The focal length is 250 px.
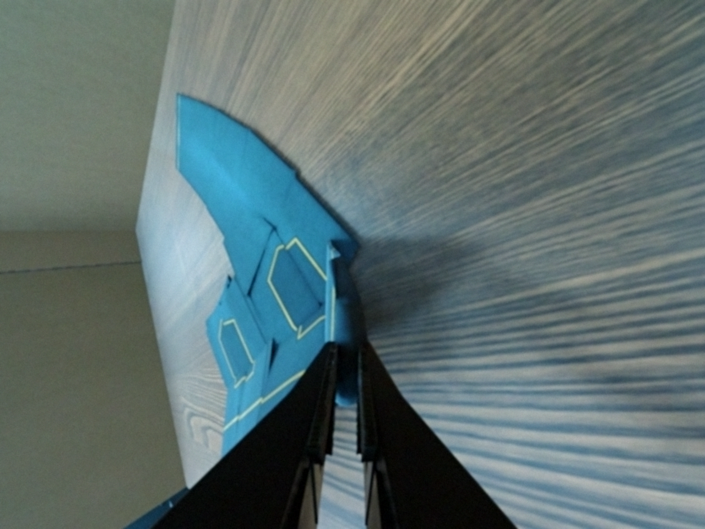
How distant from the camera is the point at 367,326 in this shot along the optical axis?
0.17 meters

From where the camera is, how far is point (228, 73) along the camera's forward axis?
0.26 m

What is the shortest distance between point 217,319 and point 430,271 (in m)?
0.28

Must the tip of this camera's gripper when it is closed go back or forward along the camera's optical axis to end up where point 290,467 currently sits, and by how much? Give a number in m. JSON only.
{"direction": "back", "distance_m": 0.056}

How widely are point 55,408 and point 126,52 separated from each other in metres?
0.79

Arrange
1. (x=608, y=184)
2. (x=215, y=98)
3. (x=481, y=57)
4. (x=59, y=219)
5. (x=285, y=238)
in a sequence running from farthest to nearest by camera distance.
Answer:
(x=59, y=219) > (x=215, y=98) > (x=285, y=238) > (x=481, y=57) > (x=608, y=184)

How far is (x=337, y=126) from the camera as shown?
16.6cm

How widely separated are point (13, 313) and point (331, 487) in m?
0.90

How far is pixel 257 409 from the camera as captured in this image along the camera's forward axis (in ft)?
0.63

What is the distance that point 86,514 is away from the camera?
0.57m

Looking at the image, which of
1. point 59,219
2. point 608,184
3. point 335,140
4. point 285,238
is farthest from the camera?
point 59,219

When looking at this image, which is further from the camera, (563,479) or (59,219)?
(59,219)

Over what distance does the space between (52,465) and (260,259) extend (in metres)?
0.82

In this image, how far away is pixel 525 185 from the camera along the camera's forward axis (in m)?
0.10

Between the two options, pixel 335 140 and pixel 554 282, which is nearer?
pixel 554 282

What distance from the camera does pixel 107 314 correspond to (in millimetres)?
705

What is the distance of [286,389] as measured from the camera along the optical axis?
0.16m

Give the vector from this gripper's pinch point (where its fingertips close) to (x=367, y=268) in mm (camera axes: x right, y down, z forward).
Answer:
(11, -32, 67)

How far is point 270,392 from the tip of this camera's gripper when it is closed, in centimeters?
12.1

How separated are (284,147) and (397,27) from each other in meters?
0.12

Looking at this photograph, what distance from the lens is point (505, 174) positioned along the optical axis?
0.344ft

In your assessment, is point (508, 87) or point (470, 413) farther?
point (470, 413)

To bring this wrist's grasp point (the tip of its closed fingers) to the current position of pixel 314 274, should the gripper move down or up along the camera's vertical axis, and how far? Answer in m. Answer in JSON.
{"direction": "up", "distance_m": 0.027}

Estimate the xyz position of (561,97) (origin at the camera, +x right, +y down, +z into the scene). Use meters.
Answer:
(0.077, -0.062, 0.090)

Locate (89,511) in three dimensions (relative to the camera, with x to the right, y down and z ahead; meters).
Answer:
(-0.612, 0.575, 0.571)

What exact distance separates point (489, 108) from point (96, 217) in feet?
3.23

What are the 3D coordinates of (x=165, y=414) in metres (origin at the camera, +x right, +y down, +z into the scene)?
(-0.544, 0.435, 0.713)
